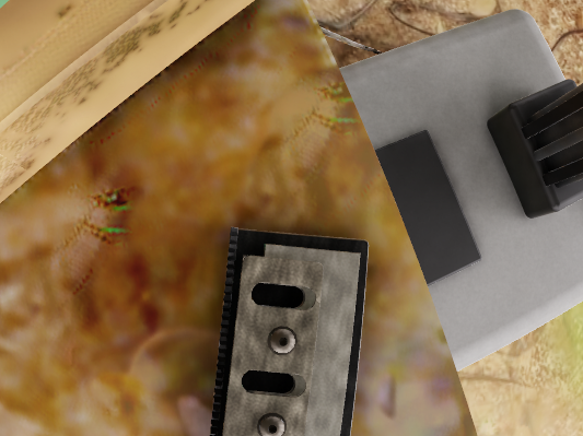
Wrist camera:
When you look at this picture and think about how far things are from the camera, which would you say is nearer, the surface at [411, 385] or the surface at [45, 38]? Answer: the surface at [45, 38]
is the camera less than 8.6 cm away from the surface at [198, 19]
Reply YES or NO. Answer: NO
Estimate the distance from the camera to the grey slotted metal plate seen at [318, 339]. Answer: 16.8 cm
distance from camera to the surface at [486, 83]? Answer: 81.6 cm
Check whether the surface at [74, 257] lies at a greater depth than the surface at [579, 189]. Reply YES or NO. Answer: NO
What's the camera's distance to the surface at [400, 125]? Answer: 79.3 cm
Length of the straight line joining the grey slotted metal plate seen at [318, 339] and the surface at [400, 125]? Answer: 66.3 cm
